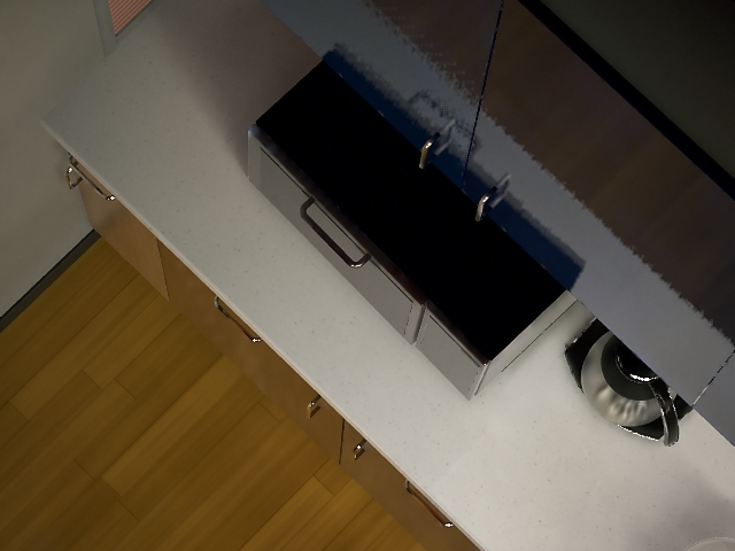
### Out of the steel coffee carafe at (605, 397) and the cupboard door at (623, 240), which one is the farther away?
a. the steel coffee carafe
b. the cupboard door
a. the steel coffee carafe

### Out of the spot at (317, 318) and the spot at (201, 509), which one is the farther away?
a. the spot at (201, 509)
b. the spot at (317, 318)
a. the spot at (201, 509)

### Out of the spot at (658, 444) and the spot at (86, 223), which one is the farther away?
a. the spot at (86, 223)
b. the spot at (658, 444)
a. the spot at (86, 223)

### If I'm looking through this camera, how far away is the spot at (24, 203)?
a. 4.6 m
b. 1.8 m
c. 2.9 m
a. 4.6 m

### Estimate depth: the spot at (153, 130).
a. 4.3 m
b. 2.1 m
a. 4.3 m

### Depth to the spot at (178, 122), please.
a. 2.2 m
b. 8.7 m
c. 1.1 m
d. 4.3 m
d. 4.3 m

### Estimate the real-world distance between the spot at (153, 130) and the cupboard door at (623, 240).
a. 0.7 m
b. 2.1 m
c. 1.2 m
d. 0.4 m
c. 1.2 m

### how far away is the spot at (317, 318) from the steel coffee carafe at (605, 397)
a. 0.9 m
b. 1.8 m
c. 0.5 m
c. 0.5 m

